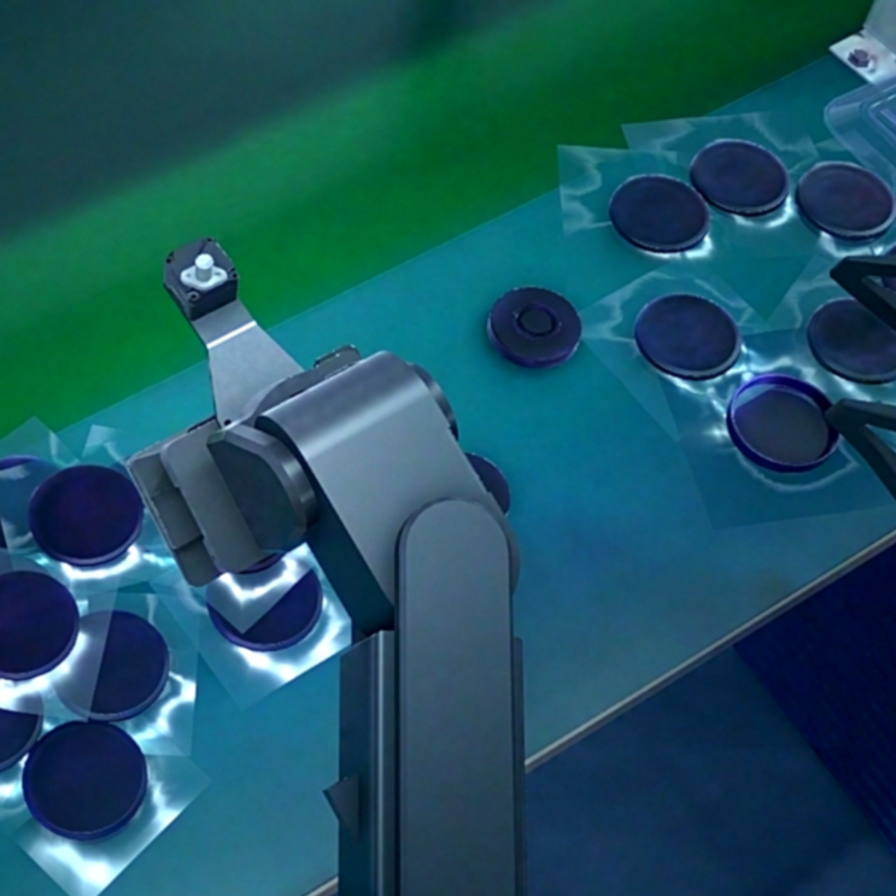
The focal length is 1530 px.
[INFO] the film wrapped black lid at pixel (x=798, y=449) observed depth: 880 millimeters.
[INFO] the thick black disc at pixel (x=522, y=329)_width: 54 millimeters.
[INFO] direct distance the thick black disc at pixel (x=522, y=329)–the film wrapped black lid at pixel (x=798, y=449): 172 millimeters.
